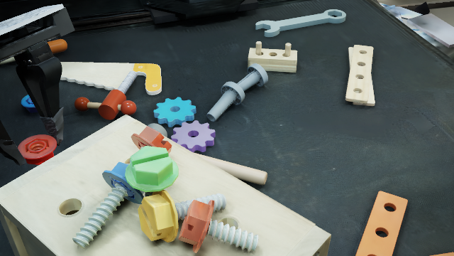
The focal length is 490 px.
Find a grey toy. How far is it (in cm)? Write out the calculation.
Location: (233, 93)
Endpoints: (207, 118), (239, 86)
Apparent size = √((239 - 207)² + (118 - 86)²) = 45 px
Real size ≈ 5.9 cm
Depth = focal length · real size / apparent size = 490 · 5.9 / 45 = 64.2 cm
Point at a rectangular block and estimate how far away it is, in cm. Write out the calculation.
Location: (269, 57)
Endpoints: (248, 55), (297, 58)
Apparent size = √((297 - 248)² + (58 - 55)²) = 49 px
Real size ≈ 7.1 cm
Depth = focal length · real size / apparent size = 490 · 7.1 / 49 = 71.0 cm
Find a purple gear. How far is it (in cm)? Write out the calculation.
Location: (202, 134)
Endpoints: (173, 130), (214, 141)
Apparent size = √((214 - 173)² + (141 - 130)²) = 42 px
Real size ≈ 5.4 cm
Depth = focal length · real size / apparent size = 490 · 5.4 / 42 = 63.0 cm
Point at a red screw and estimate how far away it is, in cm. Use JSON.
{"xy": [196, 225], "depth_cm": 29.1}
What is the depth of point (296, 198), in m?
0.518
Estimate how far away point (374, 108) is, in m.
0.646
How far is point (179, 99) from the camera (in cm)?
64.9
